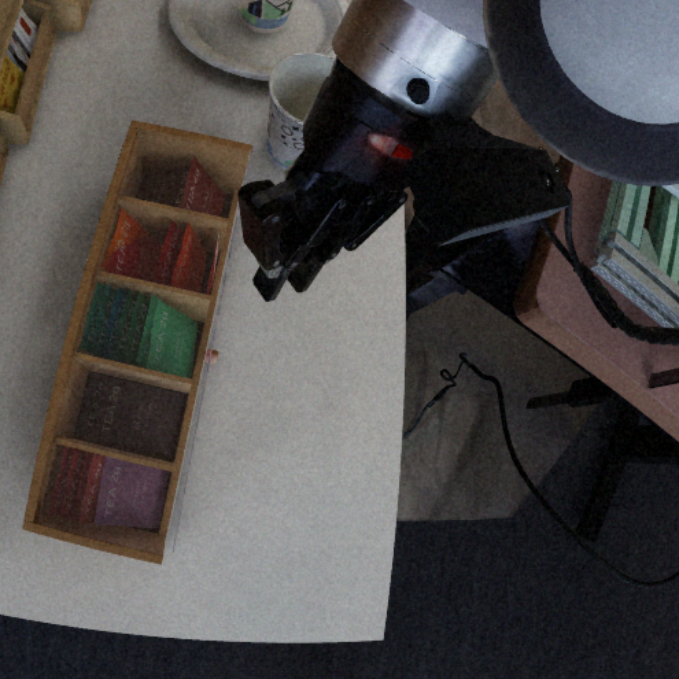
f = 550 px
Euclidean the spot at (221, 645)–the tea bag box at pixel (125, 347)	1144 mm
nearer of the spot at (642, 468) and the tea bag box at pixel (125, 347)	the tea bag box at pixel (125, 347)
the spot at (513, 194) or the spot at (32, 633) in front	the spot at (513, 194)
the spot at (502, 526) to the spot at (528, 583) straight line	218 mm
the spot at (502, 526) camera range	1509 mm
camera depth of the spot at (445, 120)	264 mm
